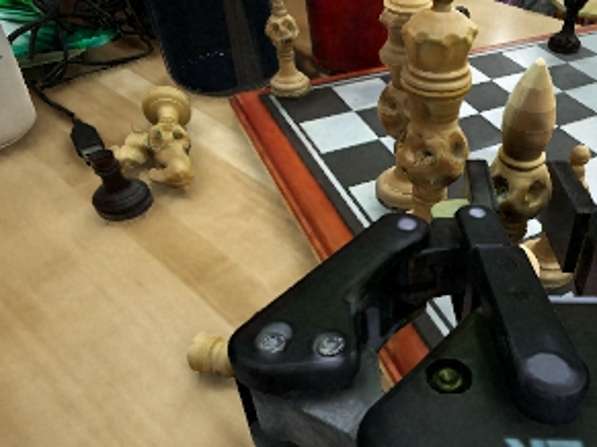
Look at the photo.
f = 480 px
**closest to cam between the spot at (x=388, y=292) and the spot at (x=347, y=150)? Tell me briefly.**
The spot at (x=388, y=292), I think.

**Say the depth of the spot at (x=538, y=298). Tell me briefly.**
Looks like 78 mm.

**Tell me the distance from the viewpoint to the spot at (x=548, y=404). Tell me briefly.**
61 mm, roughly.

